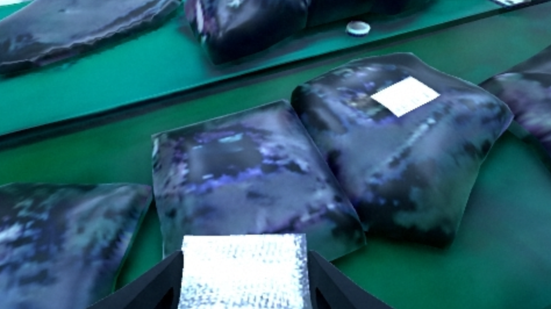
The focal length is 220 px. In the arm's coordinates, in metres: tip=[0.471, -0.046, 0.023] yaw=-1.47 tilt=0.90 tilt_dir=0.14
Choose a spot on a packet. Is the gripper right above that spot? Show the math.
Packet: pixel (366, 155)
Going straight down, the gripper lands at: (252, 276)
Gap right in the image ≈ 0.098 m
Gap up in the image ≈ 0.090 m
Image right, in the arm's axes = (cos(yaw), sin(yaw)) = (cos(-1.47), sin(-1.47)) = (0.101, -0.995)
Image up, in the arm's axes = (-sin(yaw), cos(yaw)) = (0.995, 0.101)
Move = gap right · image right + gap up · image up = 0.098 · (0.101, -0.995) + 0.090 · (0.995, 0.101) = (0.099, -0.088) m
New position = tip + move = (0.471, -0.046) + (0.099, -0.088) = (0.570, -0.134) m
Length of the move = √(0.099² + (-0.088)²) = 0.132 m
Lined up (within 0.02 m)? 0.132 ≥ 0.02, so no
